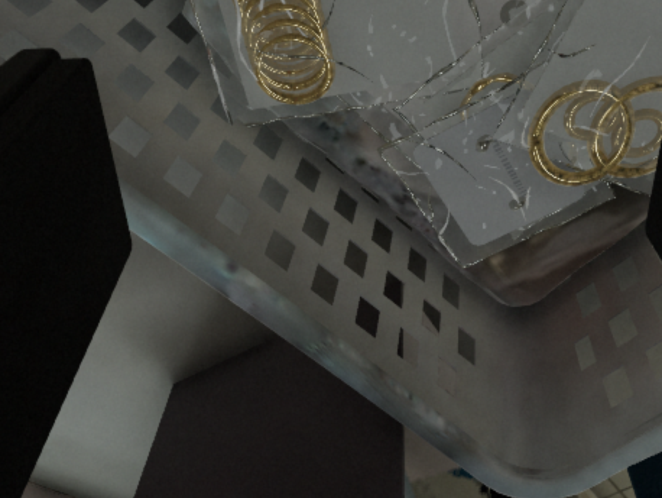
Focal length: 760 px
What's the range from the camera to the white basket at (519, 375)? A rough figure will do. The white basket at (519, 375) sits about 22 cm away.
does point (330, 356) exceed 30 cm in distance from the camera No.
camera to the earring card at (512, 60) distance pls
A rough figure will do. Estimated at 18 cm.
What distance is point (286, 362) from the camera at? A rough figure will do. 26 cm, roughly.
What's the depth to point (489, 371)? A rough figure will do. Its depth is about 22 cm.
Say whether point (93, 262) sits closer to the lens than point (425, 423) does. Yes.
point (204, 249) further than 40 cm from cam No.
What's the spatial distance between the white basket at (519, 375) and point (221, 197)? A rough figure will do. Roughly 10 cm in a straight line.
